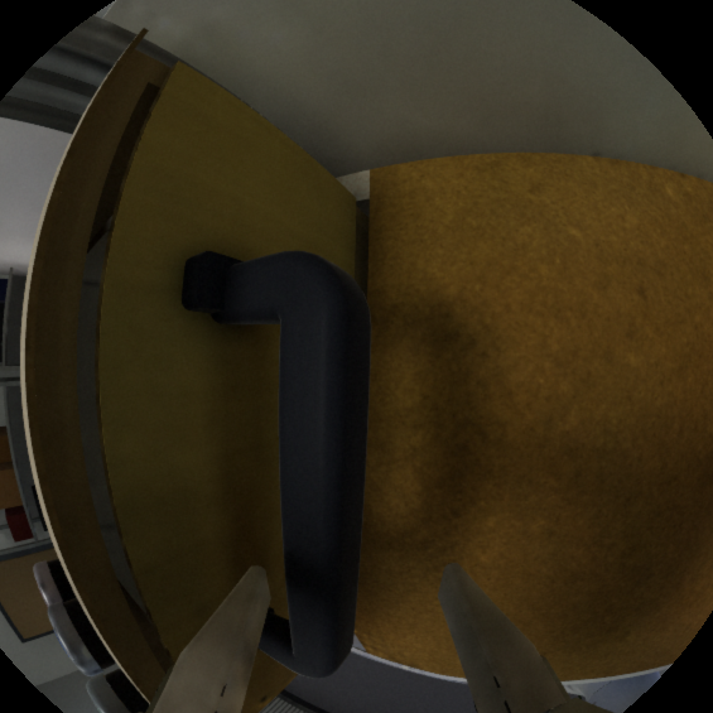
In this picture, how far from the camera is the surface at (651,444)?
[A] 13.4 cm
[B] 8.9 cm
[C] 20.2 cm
A
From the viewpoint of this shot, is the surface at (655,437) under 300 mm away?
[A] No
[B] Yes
B
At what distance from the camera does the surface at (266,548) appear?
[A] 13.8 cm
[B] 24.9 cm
A
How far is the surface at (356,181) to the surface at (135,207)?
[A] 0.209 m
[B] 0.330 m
A
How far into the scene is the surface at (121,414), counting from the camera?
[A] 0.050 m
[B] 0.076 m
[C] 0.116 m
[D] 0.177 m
B
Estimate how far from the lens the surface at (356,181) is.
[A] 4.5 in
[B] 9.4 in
B
